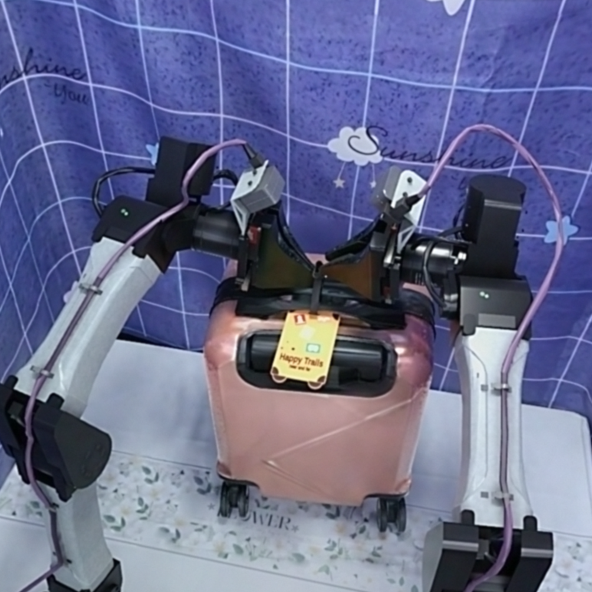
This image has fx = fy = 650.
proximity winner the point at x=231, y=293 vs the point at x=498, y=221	The point at x=498, y=221
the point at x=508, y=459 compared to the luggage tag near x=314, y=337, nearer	The point at x=508, y=459
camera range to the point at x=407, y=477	97.0 centimeters
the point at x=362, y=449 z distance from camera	90.5 centimeters
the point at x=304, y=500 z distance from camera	101.8 centimeters
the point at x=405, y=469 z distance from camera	94.2 centimeters
